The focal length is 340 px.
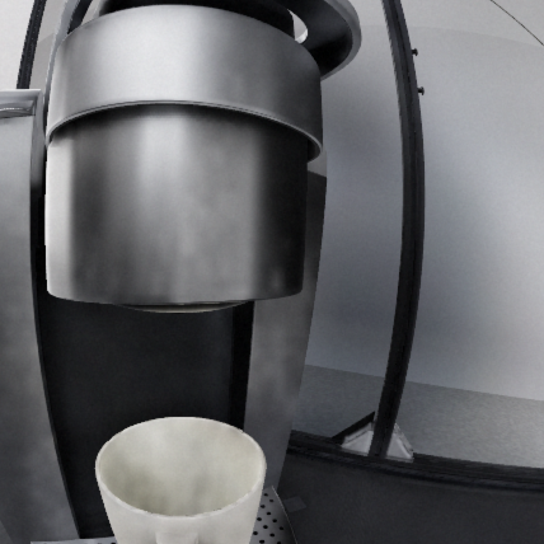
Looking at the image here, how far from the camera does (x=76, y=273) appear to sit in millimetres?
81

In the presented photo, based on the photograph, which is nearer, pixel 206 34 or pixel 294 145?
pixel 206 34

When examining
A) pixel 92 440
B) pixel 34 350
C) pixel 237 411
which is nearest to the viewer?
pixel 34 350

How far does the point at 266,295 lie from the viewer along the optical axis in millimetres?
97

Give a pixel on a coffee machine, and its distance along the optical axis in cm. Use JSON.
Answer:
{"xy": [181, 212], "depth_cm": 8.1}

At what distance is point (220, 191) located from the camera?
0.085 metres

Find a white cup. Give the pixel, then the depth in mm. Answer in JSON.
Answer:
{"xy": [183, 517], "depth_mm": 96}

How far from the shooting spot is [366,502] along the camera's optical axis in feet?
0.827

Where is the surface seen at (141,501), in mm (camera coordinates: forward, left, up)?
(153, 71, -131)

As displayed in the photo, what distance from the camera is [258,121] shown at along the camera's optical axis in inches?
3.52

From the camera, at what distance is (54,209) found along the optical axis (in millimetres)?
85

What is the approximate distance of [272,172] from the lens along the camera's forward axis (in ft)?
0.310

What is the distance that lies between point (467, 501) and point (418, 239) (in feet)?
0.831

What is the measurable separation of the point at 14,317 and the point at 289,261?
0.119 metres

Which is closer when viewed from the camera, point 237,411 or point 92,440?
point 92,440

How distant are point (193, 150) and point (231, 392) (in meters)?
0.169

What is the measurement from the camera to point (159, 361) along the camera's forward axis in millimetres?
185

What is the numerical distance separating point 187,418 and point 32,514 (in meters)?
0.116

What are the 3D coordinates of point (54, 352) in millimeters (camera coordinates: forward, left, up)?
(147, 113, -40)
